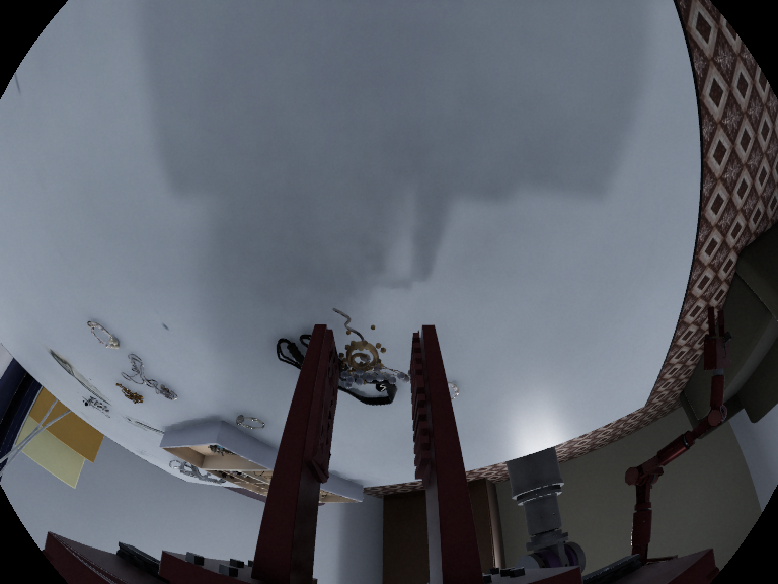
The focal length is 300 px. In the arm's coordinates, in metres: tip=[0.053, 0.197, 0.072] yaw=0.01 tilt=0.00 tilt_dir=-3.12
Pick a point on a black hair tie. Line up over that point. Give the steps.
Black hair tie: at (375, 400)
Going straight down, the gripper lands at: (377, 291)
Error right in the picture: about -0.004 m
Error up in the picture: about -0.084 m
Picture right, in the arm's axes = (cos(yaw), sin(yaw)) = (cos(0.01), sin(0.01)) = (1.000, 0.010)
Picture up, in the arm's axes = (-sin(yaw), cos(yaw)) = (-0.010, 1.000)
Move = error right * picture right + error up * picture up = -0.004 * (1.000, 0.010) + (-0.084) * (-0.010, 1.000) = (-0.003, -0.084) m
Target = tip + move = (0.053, 0.197) + (-0.003, -0.084) = (0.050, 0.113) m
Distance to move = sqrt((-0.003)^2 + (-0.084)^2) = 0.084 m
Lined up to begin with (within 0.02 m)? 0.084 >= 0.02, so no
